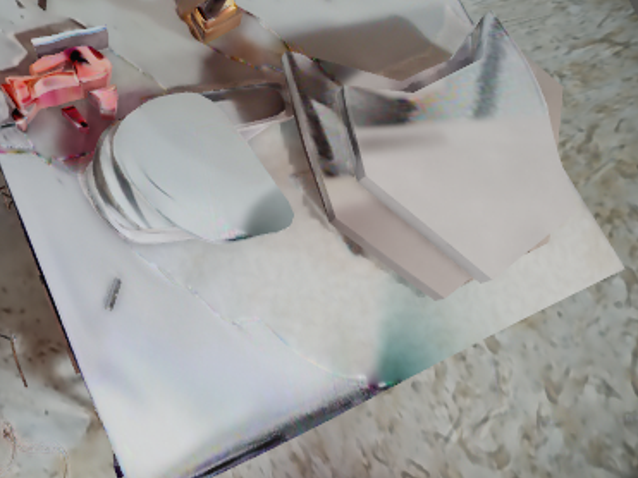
What is the true length of the white curved shell seen at <165, 169>, not its size in pixels?
around 341 millimeters
I'm curious how wide the white curved shell seen at <165, 169> is.
around 236 millimeters
What's the z-distance of the white curved shell seen at <165, 169> from the camera?
around 1079 millimeters
